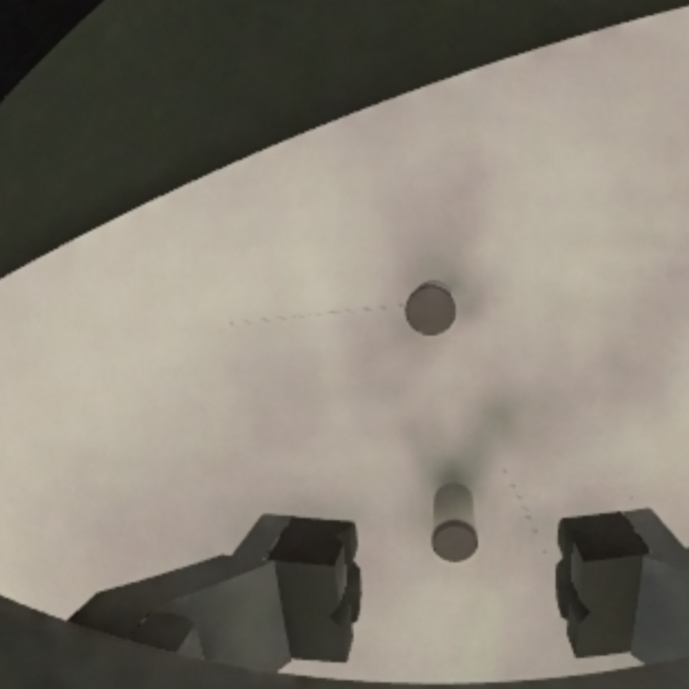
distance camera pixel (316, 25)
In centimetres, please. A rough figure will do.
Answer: I'd say 10 centimetres.
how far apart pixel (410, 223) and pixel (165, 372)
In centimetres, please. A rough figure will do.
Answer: Approximately 6 centimetres.
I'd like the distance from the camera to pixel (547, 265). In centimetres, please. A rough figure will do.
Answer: I'd estimate 9 centimetres.
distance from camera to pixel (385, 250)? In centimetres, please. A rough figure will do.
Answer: Close to 10 centimetres.
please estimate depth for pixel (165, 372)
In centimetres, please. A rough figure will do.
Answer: I'd estimate 11 centimetres.
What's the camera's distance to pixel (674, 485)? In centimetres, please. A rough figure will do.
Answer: Estimated at 10 centimetres.
